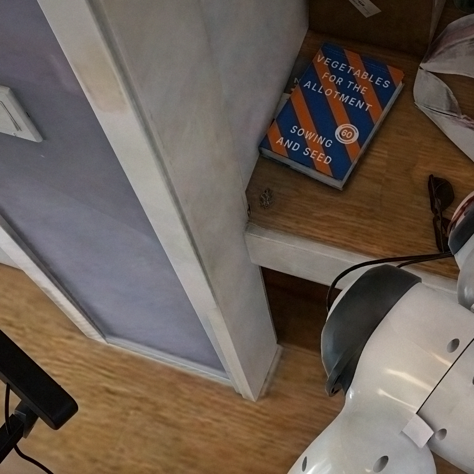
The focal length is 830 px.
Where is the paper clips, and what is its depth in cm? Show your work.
Location: (265, 198)
Edge pixels: (265, 189), (268, 208)
Apparent span = √((268 − 265)² + (208 − 189)²) = 19 px
Actual span ≈ 3.3 cm
Depth = focal length × actual span / apparent span = 830 × 3.3 / 19 = 144.2 cm
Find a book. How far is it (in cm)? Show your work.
Location: (318, 138)
Edge pixels: (298, 172), (365, 56)
Apparent span = √((365 − 298)² + (172 − 56)²) = 134 px
Actual span ≈ 23.9 cm
Depth = focal length × actual span / apparent span = 830 × 23.9 / 134 = 148.0 cm
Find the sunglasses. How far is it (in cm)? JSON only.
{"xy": [445, 192], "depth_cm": 136.0}
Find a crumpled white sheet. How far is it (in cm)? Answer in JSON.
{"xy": [452, 54], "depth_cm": 142.5}
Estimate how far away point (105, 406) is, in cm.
205.2
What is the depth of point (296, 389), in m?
2.007
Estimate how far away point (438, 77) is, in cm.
145.4
